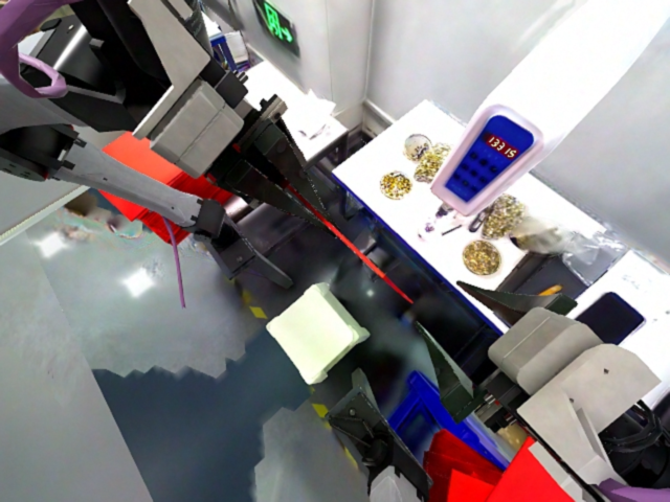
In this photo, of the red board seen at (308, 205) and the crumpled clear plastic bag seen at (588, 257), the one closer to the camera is the red board.
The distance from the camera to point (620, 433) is 142 mm.
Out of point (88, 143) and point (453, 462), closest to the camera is point (88, 143).
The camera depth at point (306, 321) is 873 mm.
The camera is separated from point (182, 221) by 478 mm.
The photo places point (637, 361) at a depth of 104 mm.
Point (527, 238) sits 577 mm from the camera.
